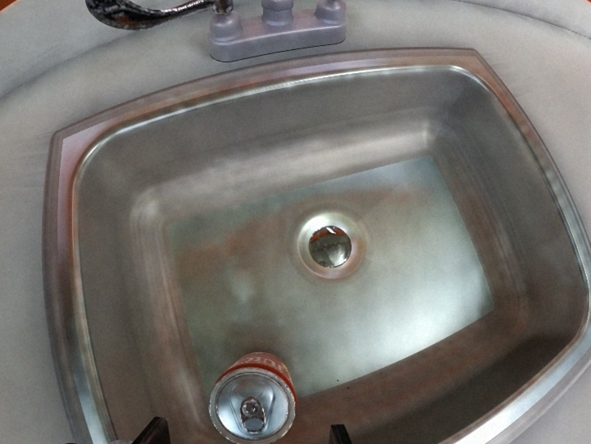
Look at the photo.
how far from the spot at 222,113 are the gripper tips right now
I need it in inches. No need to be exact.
About 9 inches from the spot at 222,113.

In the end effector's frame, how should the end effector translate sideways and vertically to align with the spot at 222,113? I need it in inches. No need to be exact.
It's 1 inch left and 9 inches up.

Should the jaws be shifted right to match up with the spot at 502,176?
Yep

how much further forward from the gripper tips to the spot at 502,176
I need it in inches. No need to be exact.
4 inches forward.

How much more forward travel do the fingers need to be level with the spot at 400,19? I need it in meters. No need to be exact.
That'd be 0.09 meters.

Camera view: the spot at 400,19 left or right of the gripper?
Right, judging by the image.

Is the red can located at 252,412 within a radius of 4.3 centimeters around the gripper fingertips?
Yep

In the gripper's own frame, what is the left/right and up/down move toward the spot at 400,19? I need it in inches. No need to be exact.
You'd move 6 inches right and 15 inches up.

